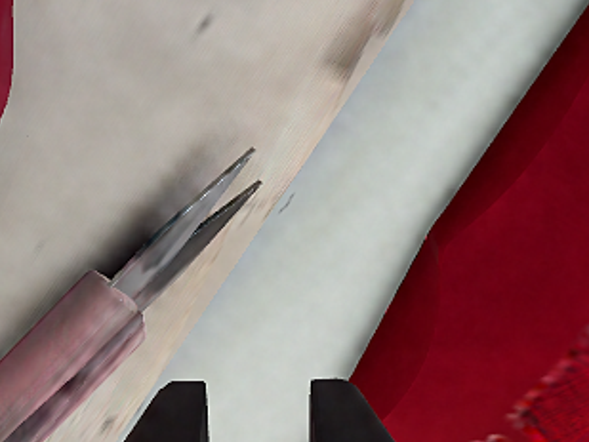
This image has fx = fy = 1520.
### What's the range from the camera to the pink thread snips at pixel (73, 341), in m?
0.290

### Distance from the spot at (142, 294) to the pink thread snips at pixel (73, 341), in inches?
1.0

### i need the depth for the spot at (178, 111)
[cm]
28.5

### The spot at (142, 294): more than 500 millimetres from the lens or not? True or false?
false

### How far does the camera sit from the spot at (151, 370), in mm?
355

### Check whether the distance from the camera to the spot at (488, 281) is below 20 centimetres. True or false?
false

